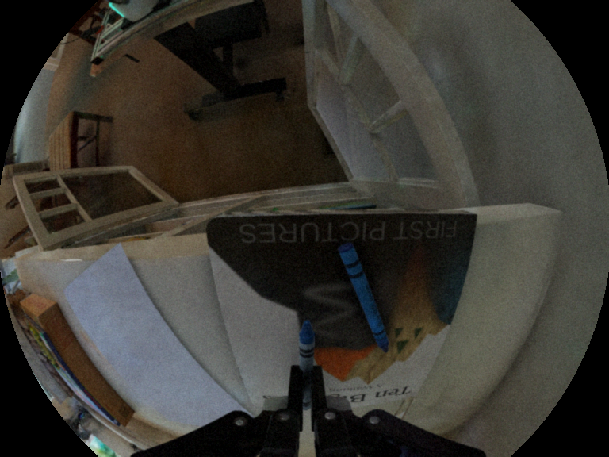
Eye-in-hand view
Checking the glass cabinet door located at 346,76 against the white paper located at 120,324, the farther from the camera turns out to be the glass cabinet door.
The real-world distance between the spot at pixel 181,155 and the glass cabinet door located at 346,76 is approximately 118 centimeters.
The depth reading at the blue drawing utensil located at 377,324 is 11 centimeters.
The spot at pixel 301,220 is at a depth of 10 centimeters.
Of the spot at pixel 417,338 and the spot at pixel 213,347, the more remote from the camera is the spot at pixel 213,347.
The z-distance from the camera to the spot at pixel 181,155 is 114 centimeters.
